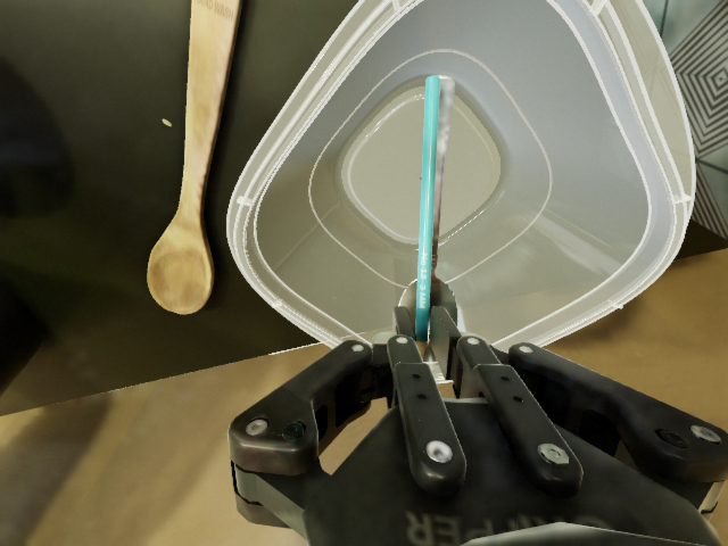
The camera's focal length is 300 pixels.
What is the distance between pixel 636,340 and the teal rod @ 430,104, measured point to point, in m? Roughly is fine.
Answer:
About 0.21 meters.
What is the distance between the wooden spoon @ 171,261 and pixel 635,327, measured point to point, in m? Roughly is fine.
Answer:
About 0.34 meters.
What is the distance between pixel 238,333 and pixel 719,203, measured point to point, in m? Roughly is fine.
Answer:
About 0.32 meters.
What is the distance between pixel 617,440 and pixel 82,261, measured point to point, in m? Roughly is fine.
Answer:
About 0.34 meters.
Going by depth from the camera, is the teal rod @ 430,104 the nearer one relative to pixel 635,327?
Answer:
Yes.
